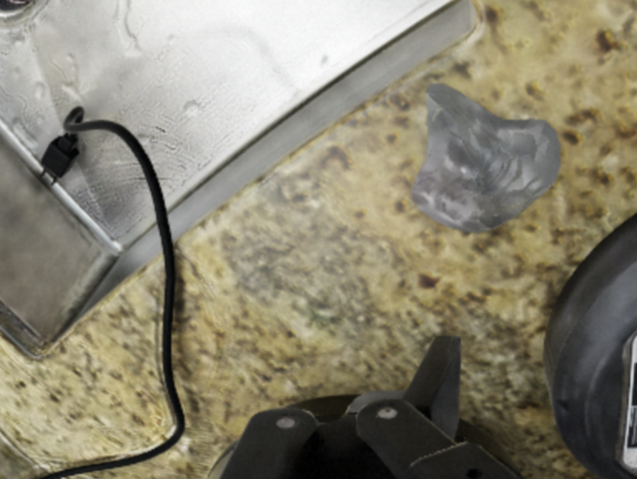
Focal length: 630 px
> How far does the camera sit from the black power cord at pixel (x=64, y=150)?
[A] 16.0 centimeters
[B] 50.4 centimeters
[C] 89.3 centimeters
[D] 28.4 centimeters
[B] 50.4 centimeters
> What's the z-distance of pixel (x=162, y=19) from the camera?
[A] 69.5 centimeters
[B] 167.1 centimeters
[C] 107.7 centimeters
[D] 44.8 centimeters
[D] 44.8 centimeters
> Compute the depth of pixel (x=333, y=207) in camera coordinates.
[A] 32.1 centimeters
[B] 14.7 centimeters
[A] 32.1 centimeters
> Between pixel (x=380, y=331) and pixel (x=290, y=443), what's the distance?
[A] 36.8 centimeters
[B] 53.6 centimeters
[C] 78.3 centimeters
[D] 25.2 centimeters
[D] 25.2 centimeters
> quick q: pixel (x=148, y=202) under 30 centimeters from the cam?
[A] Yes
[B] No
[B] No
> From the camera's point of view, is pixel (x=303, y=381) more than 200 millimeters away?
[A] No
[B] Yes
[B] Yes
